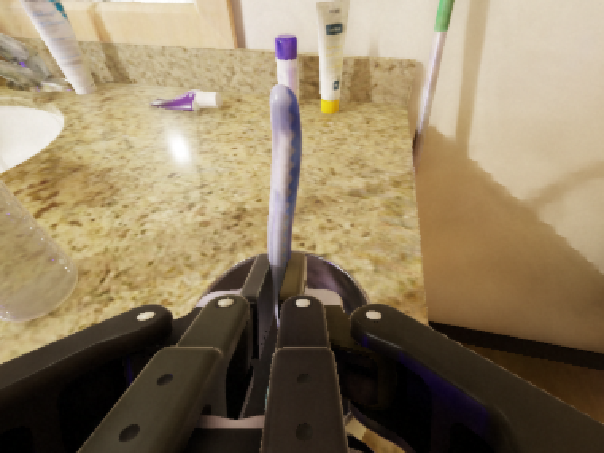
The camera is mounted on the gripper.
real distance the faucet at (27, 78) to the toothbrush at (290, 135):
74.9 centimetres.
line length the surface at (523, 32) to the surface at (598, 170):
31.9 centimetres.
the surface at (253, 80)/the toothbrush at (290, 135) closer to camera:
The toothbrush at (290, 135).
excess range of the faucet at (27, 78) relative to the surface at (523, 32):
16.5 centimetres.
